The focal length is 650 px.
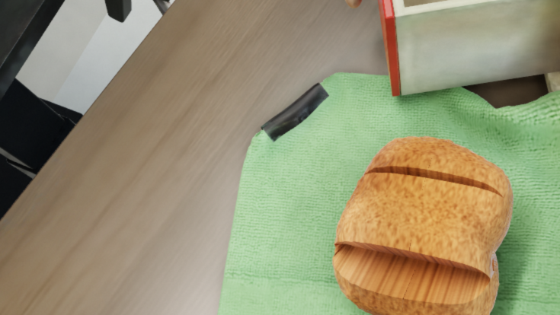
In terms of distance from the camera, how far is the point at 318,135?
43.4cm

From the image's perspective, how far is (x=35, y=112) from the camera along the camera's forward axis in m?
0.78

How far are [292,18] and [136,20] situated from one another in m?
1.03

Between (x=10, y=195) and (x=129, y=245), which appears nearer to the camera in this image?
(x=129, y=245)

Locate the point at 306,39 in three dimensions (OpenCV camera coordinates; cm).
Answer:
(1.9, -8.4, 46.9)

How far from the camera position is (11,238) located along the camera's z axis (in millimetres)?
457

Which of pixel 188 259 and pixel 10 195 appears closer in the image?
pixel 188 259

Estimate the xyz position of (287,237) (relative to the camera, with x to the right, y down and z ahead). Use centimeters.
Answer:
(0.5, 5.1, 40.9)

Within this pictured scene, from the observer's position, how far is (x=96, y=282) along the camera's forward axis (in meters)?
0.43

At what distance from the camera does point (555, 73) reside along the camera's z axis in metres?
0.41

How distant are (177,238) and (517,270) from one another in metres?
0.21

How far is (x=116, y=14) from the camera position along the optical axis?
0.66 m

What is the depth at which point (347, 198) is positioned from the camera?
1.343 feet

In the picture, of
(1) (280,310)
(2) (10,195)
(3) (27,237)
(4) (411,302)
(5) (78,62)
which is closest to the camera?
(4) (411,302)

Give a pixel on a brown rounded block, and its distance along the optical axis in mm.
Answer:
[452, 205], 323 mm

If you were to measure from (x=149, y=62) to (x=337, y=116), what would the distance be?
5.98 inches

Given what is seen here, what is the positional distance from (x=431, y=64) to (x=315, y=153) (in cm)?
9.5

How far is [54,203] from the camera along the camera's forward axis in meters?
0.46
